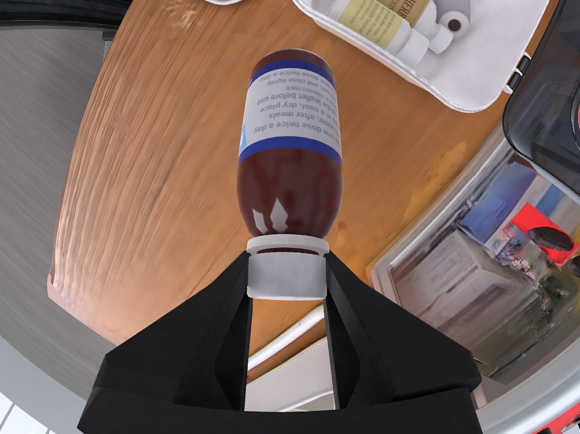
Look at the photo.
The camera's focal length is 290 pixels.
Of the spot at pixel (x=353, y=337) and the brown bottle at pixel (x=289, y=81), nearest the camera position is the spot at pixel (x=353, y=337).
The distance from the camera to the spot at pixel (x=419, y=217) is 299 mm.
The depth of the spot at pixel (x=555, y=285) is 170 mm.
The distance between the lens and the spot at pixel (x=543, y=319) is 166 mm.
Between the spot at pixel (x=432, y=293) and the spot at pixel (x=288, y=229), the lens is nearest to the spot at pixel (x=288, y=229).
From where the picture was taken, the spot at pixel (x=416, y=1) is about 173 mm away.
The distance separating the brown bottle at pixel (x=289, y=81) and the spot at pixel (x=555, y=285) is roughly 270 mm.
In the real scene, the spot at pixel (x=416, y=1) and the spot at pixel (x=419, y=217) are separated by 223 mm, point to point.
